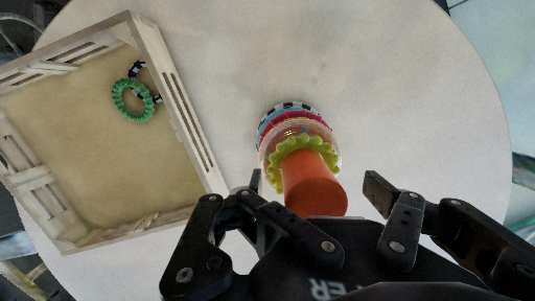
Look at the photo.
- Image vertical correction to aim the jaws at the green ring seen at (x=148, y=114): up
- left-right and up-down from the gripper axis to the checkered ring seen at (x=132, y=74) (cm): left: 24, up: 9
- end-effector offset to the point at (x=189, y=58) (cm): left: 15, up: 11, forward: 14
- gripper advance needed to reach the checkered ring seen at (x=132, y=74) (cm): 12
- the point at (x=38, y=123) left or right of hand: left
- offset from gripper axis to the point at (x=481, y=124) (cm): right: 28, up: 2
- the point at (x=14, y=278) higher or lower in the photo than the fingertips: lower
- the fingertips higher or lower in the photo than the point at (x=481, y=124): lower
